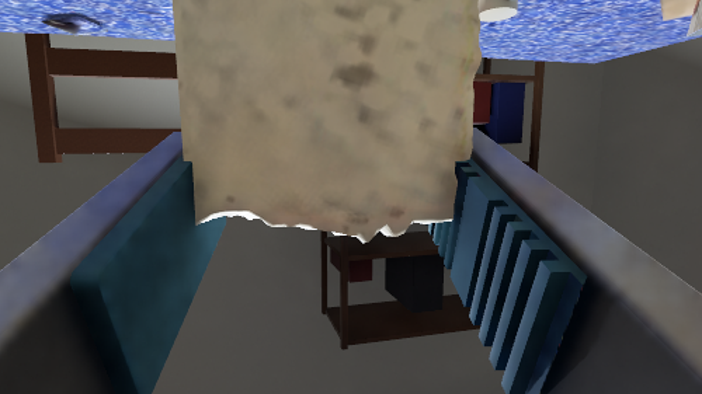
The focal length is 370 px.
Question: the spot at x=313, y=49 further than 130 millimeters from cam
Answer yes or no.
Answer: no

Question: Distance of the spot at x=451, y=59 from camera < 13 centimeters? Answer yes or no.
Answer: yes

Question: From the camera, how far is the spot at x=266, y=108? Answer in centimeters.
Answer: 6.4 centimeters

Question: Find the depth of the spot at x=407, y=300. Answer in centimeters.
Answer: 195.9 centimeters

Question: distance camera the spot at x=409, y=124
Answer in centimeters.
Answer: 6.6 centimeters

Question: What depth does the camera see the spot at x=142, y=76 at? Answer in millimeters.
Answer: 858 millimeters

